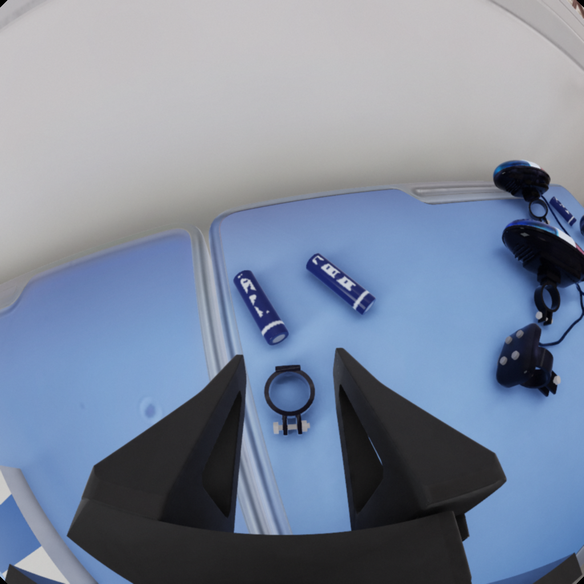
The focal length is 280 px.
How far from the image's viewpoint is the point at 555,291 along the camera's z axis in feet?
0.541

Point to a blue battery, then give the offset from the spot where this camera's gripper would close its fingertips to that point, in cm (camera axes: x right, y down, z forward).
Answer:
[322,272], offset (2.0, -4.1, 6.5)

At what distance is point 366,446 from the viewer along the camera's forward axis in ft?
0.282

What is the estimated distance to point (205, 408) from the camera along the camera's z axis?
0.221ft

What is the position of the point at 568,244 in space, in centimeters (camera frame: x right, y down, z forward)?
(23.0, -4.0, 15.0)

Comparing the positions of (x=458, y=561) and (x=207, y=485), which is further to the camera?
(x=207, y=485)

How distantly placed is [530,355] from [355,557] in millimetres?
161

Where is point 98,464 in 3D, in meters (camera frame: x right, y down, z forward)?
(-0.039, 0.035, 0.040)

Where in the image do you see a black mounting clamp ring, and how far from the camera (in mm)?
[546,316], 166 mm

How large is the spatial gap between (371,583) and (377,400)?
0.149ft

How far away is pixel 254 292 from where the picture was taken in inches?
6.53

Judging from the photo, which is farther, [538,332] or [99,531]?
[538,332]

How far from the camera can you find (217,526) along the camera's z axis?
0.059m

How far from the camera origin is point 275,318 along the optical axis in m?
0.157

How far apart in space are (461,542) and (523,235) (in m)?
0.234

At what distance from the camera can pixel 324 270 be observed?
0.177m

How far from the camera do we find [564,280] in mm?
165

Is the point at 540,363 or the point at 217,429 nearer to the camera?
the point at 217,429

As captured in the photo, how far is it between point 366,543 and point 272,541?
15mm
